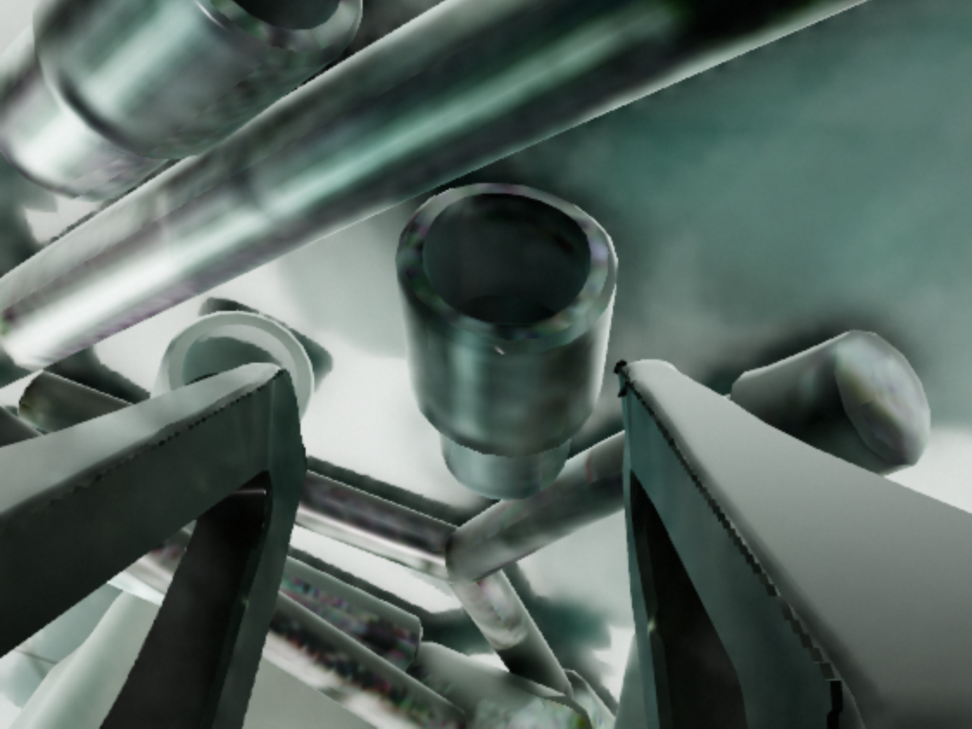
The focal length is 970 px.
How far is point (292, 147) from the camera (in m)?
0.096
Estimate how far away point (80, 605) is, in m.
0.294
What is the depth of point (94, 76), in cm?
8.7
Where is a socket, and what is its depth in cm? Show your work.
Location: (470, 320)
Edge pixels: (402, 327), (605, 356)
Span in pixels = √((605 − 402)² + (356 − 327)²) = 205 px
True span ≈ 2.3 cm
Depth = focal length × true span / span in pixels = 970 × 2.3 / 205 = 10.9 cm
